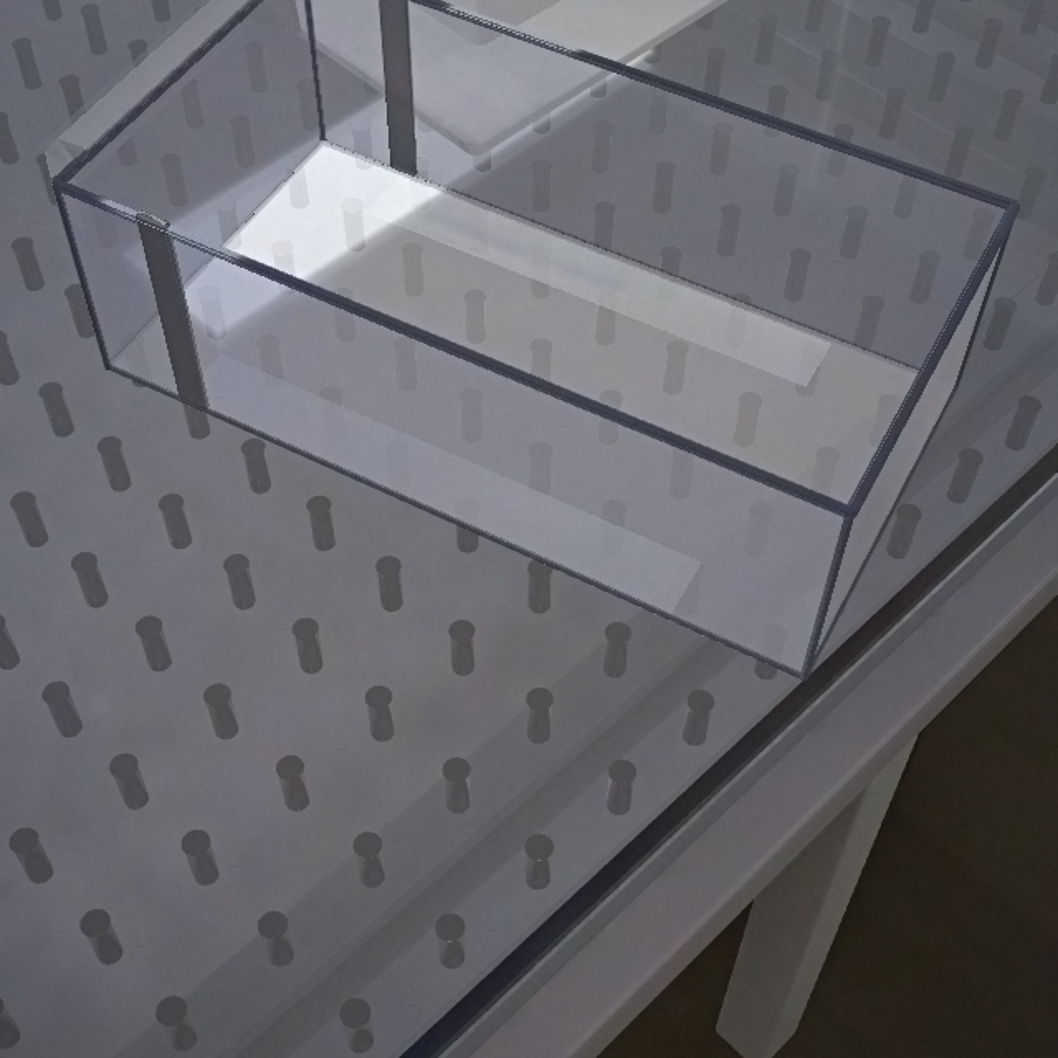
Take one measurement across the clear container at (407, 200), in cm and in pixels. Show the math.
Real size: about 20.6 cm
Edges: (109, 82), (927, 448)
Size in the image = sqrt((927 - 109)^2 + (448 - 82)^2) = 896 px
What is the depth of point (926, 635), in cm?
42.9
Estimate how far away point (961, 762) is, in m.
1.209
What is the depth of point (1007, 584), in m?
0.439
